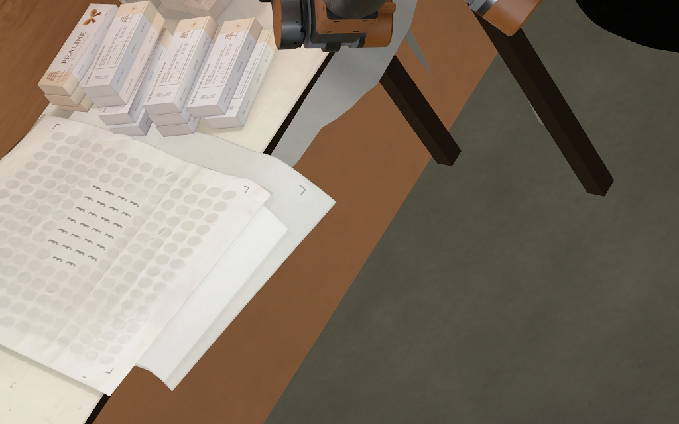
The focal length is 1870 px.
Taking depth into account, the white box near <118, 63> and the sticker sheet near <95, 299> are 35 cm apart.
Measured in 3D, the distance from the white sheet near <188, 315> to the point at <517, 8> is 93 cm.
From where the picture was taken, the sticker sheet near <95, 299> is about 237 cm away.
